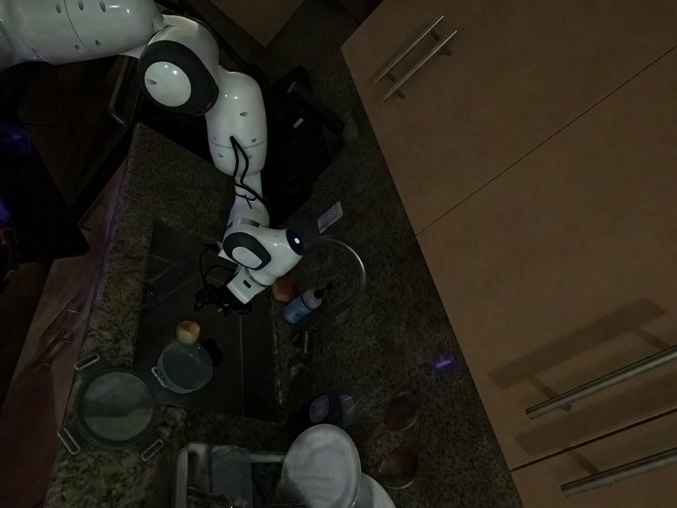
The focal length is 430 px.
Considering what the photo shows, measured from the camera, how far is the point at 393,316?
1.124 metres

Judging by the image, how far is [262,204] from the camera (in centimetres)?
101.8

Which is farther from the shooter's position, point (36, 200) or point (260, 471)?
point (36, 200)

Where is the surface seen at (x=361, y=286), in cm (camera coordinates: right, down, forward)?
(6.3, 8.8, 114.6)

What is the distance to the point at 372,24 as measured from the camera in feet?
3.899

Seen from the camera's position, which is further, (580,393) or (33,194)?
(33,194)

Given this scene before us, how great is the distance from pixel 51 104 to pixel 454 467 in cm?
259.1

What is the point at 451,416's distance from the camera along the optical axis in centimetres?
90.5

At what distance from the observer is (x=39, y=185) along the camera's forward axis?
3.616 feet

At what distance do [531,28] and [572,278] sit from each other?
0.489 m

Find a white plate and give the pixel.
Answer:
(327, 483)

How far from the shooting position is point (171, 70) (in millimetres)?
629

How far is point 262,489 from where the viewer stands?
875 millimetres

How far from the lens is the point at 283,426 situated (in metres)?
1.077

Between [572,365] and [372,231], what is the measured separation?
0.848m

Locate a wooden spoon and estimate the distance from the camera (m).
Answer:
(403, 410), 0.917 m

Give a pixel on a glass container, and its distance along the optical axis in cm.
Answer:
(183, 378), 113.0 cm

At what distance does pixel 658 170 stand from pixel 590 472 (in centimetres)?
36.4

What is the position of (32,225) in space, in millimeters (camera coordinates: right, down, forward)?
(-733, -67, 1025)

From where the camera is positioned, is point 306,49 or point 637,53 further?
point 306,49
